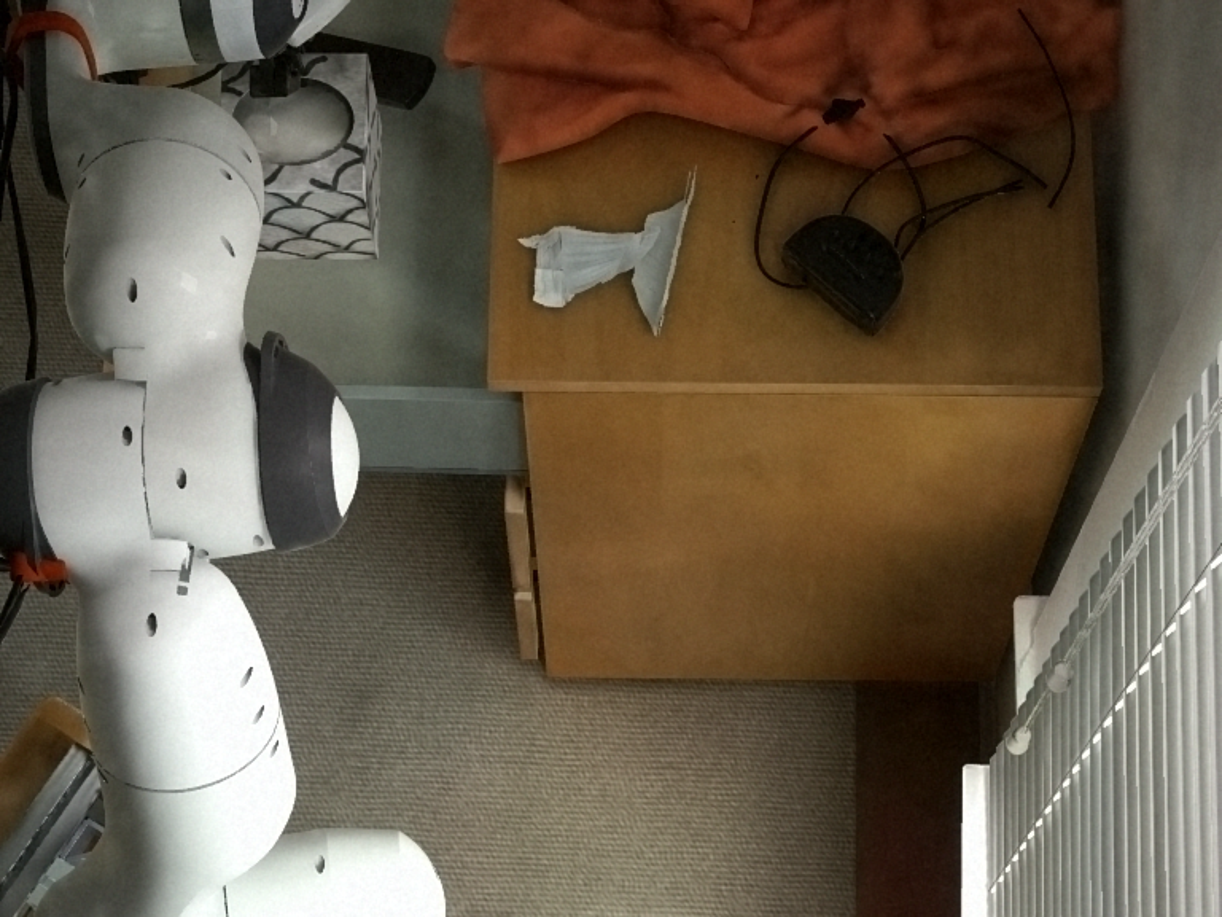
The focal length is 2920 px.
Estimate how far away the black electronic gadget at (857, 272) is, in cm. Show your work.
Actual size ~ 9.8 cm
Edge pixels: (803, 225), (897, 307)
Size in the image = sqrt((897 - 803)**2 + (307 - 225)**2) = 125 px
Depth = focal length * actual size / size in the image = 2920 * 9.8 / 125 = 228.9 cm
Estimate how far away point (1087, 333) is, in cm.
230.4
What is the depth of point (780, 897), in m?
2.92
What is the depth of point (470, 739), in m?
2.97
